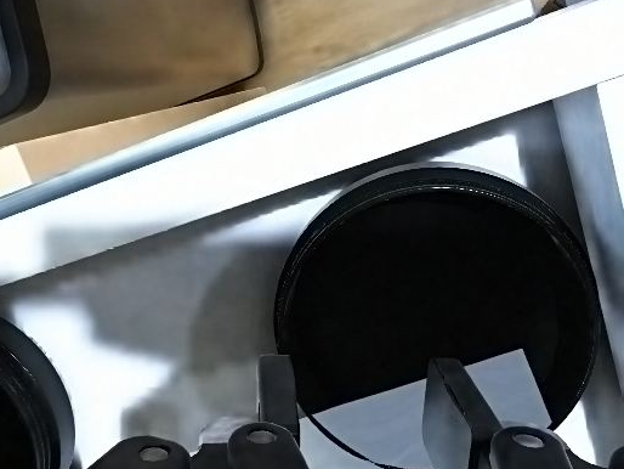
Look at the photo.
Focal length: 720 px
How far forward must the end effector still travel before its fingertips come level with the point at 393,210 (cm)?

6.6 cm

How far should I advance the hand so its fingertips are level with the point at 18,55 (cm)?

18.7 cm

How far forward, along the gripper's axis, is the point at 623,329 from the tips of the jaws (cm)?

3.4 cm

